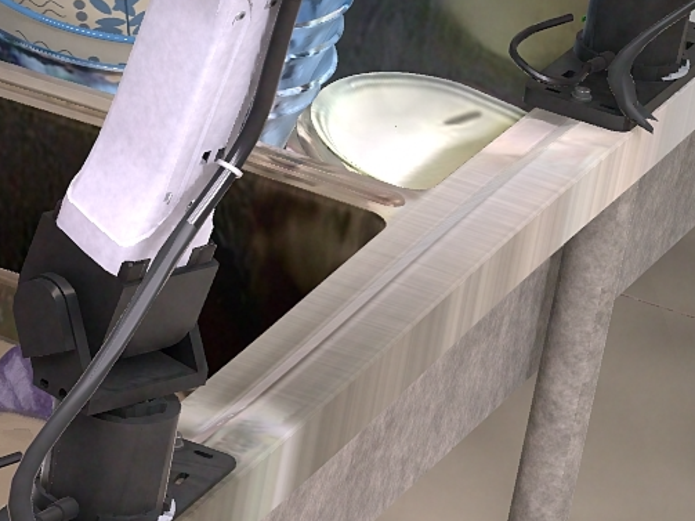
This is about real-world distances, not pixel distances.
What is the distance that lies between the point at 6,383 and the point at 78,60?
27.0 centimetres

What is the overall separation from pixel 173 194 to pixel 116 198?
28mm

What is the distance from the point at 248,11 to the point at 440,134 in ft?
3.674

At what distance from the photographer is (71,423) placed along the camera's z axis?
9.166ft

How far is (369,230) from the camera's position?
10.793 ft

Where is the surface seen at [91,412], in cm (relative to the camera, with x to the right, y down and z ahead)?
(-12.3, 7.3, 277.1)

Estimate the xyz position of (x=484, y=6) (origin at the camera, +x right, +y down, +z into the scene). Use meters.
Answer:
(0.090, -0.168, 3.814)

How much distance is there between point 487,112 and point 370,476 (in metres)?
0.516

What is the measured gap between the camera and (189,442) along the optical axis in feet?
9.577

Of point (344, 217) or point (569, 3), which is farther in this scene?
point (569, 3)

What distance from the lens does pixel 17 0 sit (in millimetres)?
3430

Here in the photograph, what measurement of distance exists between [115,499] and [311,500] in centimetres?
47.4

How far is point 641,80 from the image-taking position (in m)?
3.507

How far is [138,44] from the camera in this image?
2.731 meters

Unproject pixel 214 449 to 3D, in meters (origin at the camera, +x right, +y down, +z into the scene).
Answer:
(-0.067, 0.096, 2.917)

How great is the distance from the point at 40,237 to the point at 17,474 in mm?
137

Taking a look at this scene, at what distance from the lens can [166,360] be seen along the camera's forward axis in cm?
282.7

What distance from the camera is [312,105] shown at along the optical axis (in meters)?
3.754

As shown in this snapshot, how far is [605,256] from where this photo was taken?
11.710ft
